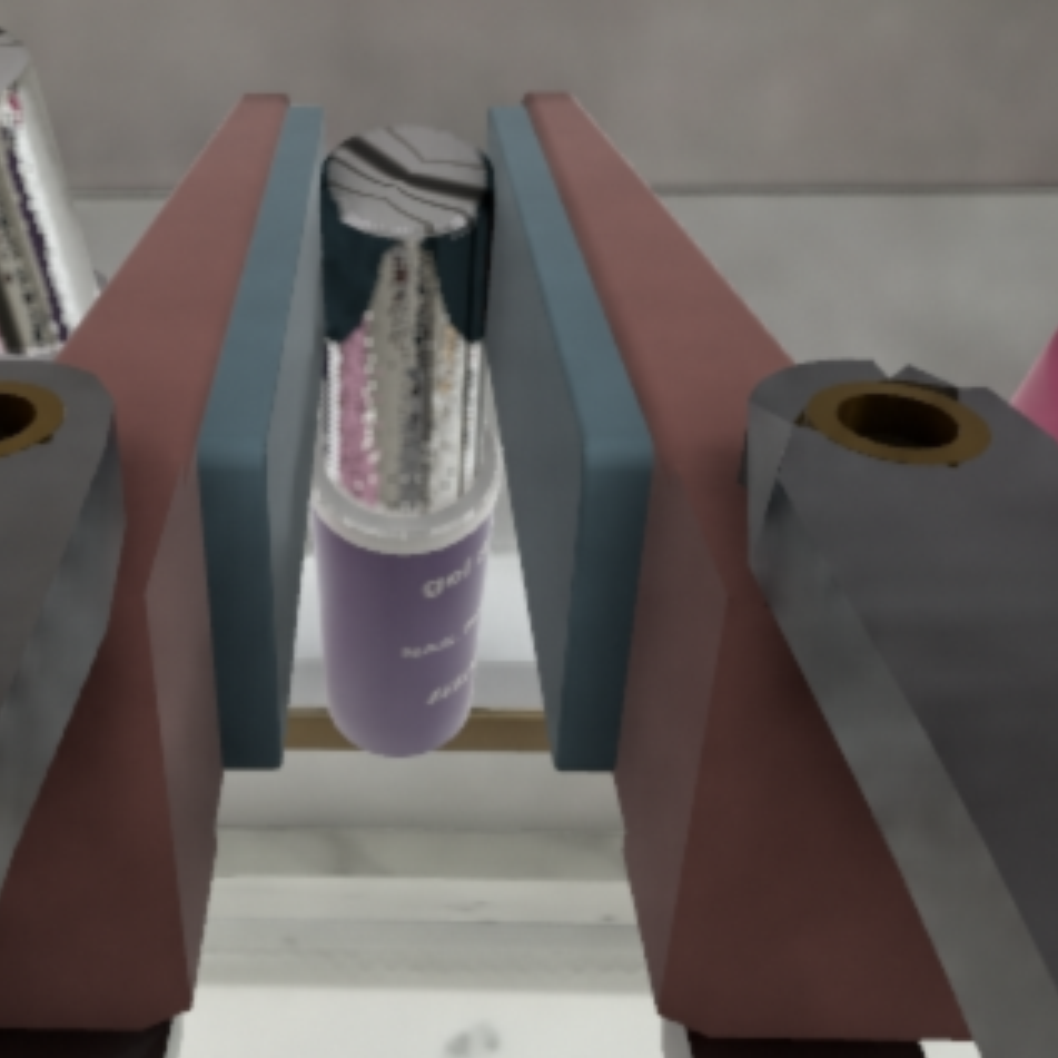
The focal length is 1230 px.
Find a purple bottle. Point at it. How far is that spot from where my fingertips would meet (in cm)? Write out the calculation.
Where the fingertips would meet: pixel (405, 220), depth ≈ 10.8 cm
Purple bottle: pixel (412, 675), depth ≈ 14.2 cm
Ahead = object depth - fingertip depth = 14.2 - 10.8 = 3.4 cm
Right of the fingertips ≈ 0.2 cm
Down from the fingertips ≈ 4.7 cm
Distance = √(ahead² + right² + down²) = √(3.4² + 0.2² + 4.7²) = 5.8 cm
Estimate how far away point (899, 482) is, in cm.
3.9
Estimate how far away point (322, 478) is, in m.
0.12
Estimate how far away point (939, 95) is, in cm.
22.8
